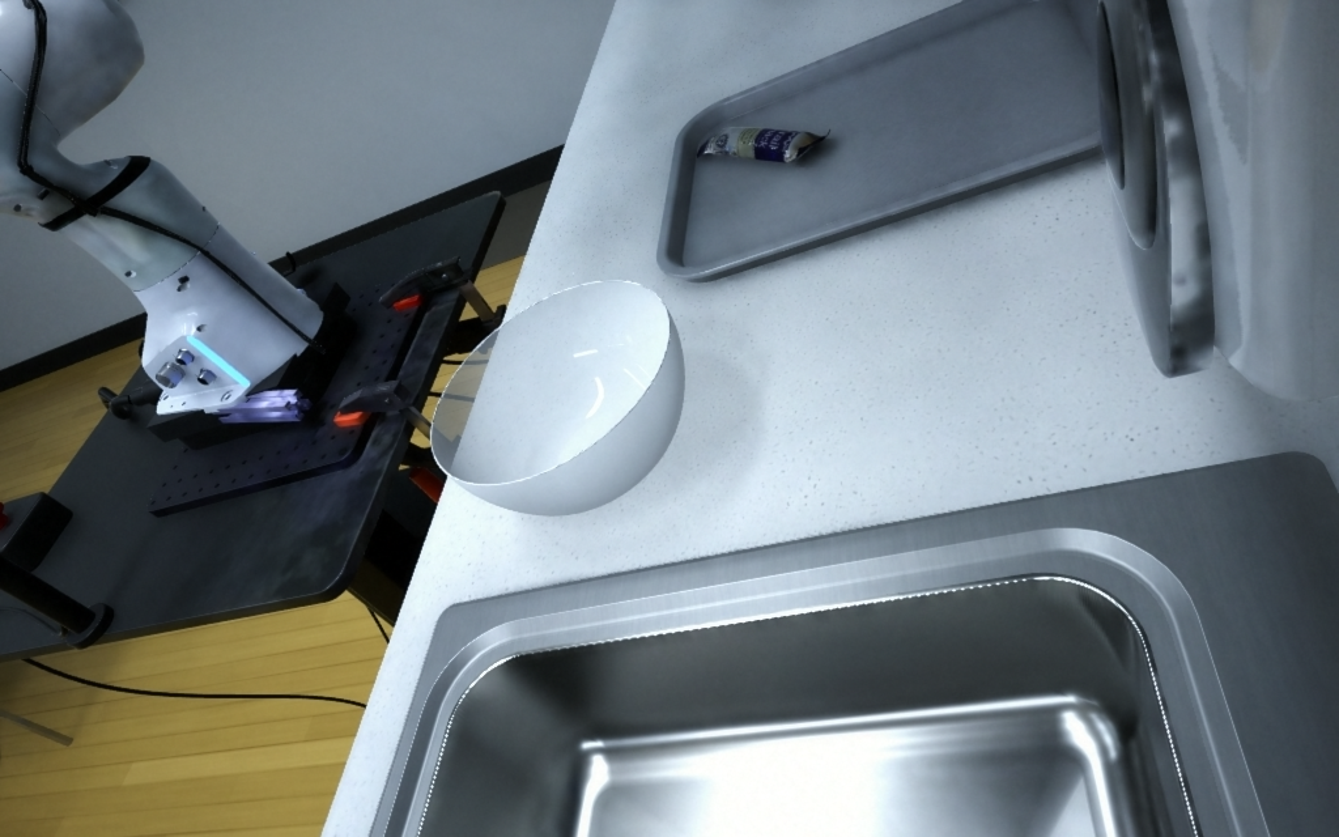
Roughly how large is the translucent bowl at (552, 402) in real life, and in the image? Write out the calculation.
Physical span: about 20.0 cm
Edge pixels: (476, 496), (666, 306)
Span in the image = sqrt((666 - 476)^2 + (496 - 306)^2) = 269 px
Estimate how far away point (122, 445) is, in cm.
118.2
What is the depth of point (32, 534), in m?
1.055
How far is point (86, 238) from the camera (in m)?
0.857
